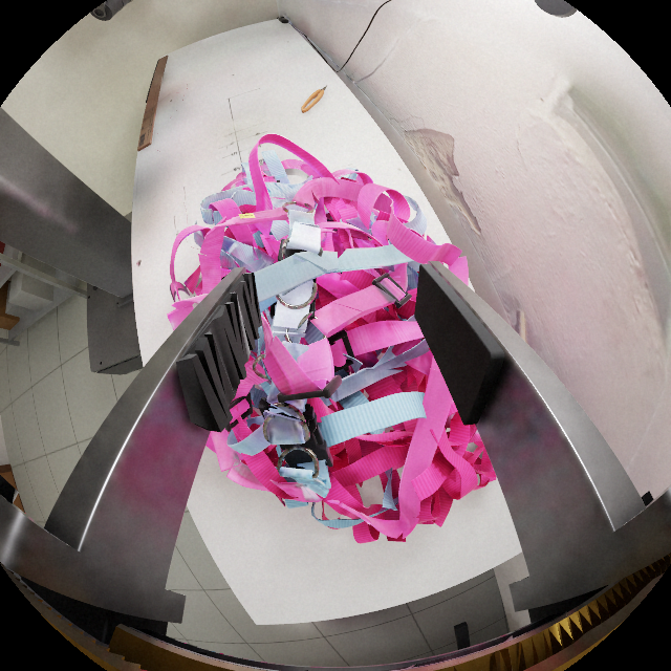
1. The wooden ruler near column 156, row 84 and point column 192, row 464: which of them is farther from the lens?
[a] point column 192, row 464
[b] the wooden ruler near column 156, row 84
b
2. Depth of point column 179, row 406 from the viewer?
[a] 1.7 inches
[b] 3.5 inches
a
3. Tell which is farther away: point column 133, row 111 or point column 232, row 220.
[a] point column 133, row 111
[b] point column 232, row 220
a
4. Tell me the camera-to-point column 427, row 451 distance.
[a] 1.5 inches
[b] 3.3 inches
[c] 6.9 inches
c
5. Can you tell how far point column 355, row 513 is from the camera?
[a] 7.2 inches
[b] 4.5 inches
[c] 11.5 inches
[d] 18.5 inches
a
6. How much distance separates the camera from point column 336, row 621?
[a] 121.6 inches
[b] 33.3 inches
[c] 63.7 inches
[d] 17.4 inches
b
